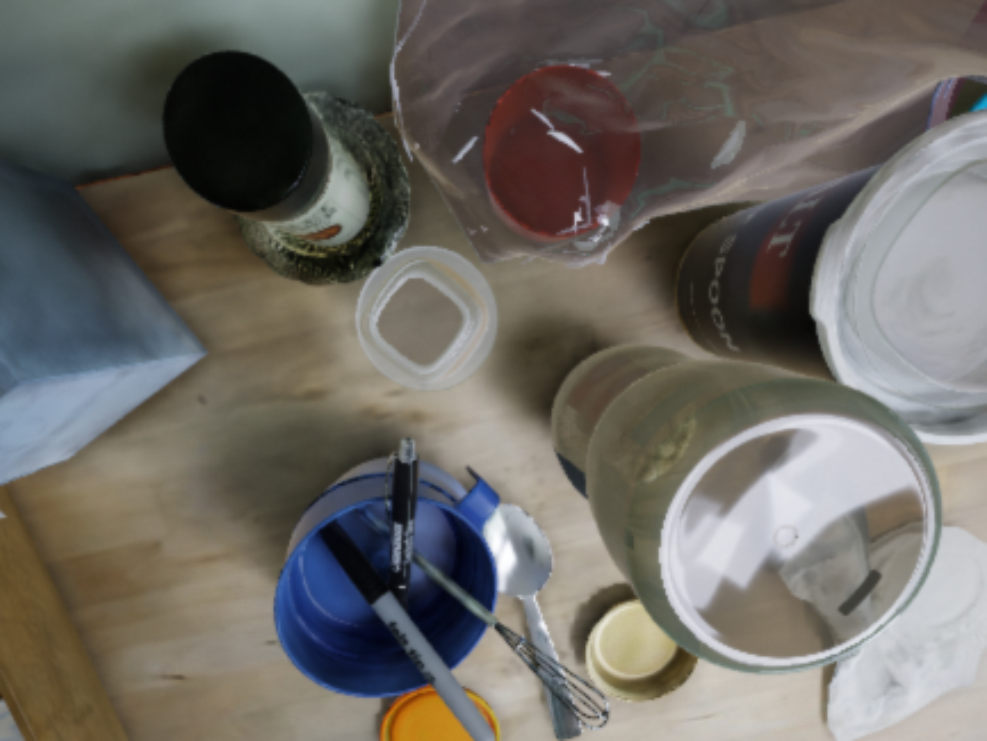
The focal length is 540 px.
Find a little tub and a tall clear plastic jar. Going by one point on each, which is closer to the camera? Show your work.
Little tub: pixel (425, 311), depth ~ 24.9 cm
Tall clear plastic jar: pixel (821, 479), depth ~ 13.7 cm
Depths: 13.7 < 24.9
Closer: tall clear plastic jar
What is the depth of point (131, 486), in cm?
32.9
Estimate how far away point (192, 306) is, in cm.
30.7
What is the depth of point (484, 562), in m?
0.285
